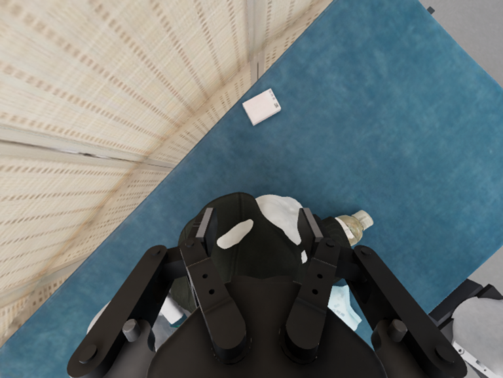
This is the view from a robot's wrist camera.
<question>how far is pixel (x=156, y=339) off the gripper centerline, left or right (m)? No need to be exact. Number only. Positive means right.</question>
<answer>-0.15</answer>
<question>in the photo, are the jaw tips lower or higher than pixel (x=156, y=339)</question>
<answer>higher</answer>
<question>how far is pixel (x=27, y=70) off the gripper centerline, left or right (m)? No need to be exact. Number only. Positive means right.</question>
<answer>-0.31</answer>
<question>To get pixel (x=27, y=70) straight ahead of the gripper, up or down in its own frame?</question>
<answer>up</answer>
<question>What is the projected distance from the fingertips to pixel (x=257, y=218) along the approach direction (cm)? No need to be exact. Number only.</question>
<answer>4</answer>
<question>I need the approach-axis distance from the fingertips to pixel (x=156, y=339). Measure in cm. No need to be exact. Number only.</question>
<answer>2</answer>
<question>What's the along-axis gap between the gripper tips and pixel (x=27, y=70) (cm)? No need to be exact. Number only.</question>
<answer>17</answer>
